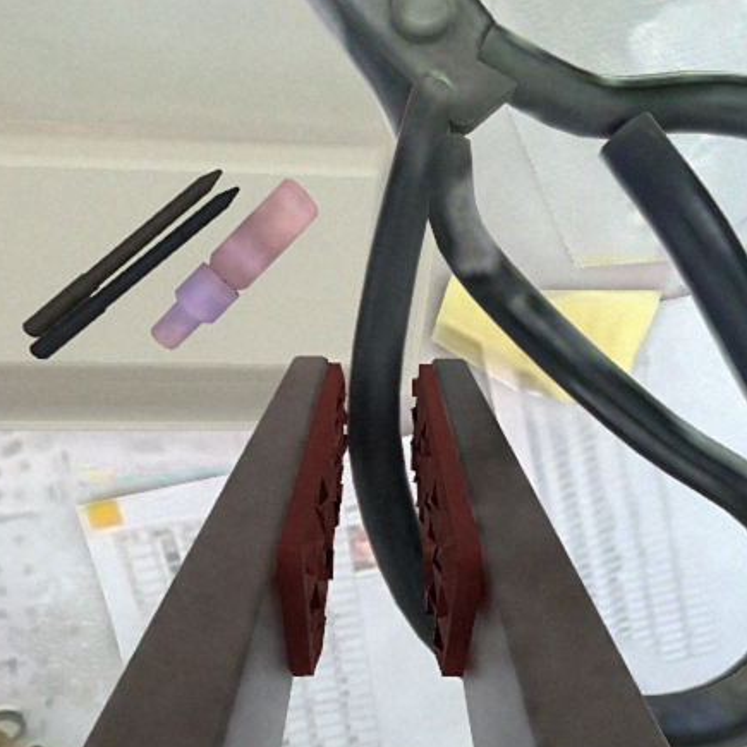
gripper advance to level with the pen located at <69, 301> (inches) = 7
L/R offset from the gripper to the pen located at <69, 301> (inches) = left by 7
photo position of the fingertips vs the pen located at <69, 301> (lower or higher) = lower
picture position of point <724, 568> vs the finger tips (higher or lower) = lower
